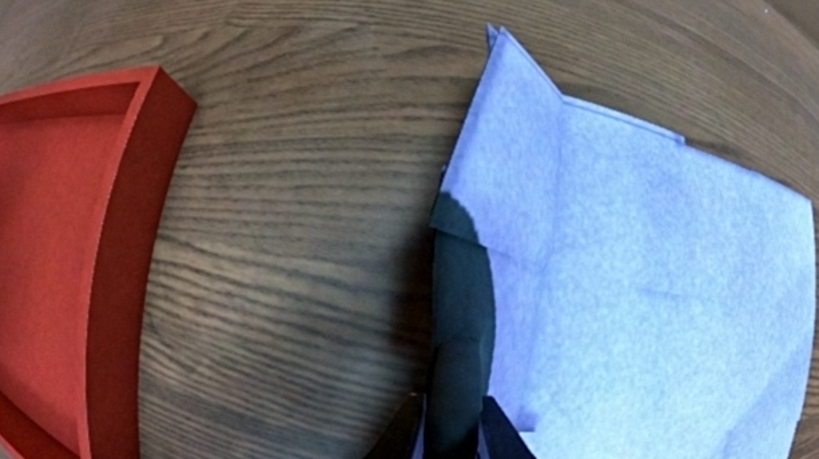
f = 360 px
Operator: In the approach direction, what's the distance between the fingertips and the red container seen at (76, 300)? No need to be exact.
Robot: around 4 centimeters
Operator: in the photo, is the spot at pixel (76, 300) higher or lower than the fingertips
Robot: higher
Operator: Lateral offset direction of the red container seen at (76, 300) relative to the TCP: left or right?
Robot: left
